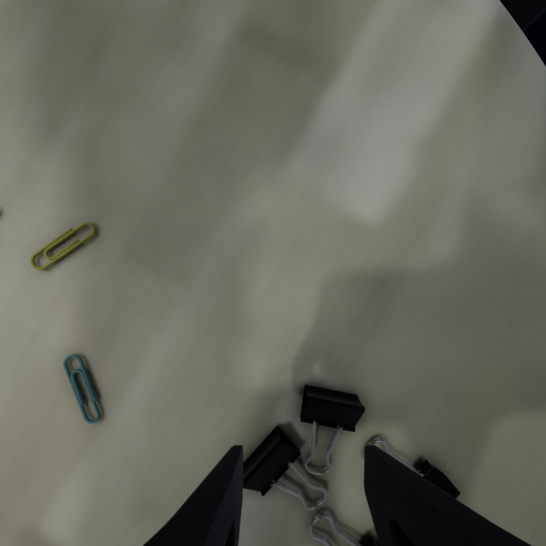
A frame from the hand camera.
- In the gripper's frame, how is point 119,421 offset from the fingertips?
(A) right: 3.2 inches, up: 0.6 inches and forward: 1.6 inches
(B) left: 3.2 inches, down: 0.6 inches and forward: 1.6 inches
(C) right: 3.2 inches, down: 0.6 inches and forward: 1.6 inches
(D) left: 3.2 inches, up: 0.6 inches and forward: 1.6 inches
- (B) left: 3.2 inches, down: 0.6 inches and forward: 1.6 inches
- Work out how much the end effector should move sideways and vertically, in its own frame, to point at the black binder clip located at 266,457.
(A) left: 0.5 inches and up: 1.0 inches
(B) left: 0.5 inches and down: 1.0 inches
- (B) left: 0.5 inches and down: 1.0 inches
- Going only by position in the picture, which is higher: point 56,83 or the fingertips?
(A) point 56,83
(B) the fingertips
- (A) point 56,83
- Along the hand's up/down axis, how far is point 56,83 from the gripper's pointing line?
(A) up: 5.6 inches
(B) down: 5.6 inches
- (A) up: 5.6 inches
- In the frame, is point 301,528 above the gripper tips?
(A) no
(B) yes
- (A) no
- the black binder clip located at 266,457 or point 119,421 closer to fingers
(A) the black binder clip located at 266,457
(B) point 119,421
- (A) the black binder clip located at 266,457
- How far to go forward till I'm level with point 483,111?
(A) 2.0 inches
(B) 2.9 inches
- (A) 2.0 inches
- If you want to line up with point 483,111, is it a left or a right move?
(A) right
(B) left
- (A) right
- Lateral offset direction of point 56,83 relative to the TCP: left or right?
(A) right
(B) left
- (B) left
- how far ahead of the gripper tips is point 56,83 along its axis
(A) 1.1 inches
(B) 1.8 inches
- (B) 1.8 inches
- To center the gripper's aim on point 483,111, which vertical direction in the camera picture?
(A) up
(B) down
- (A) up
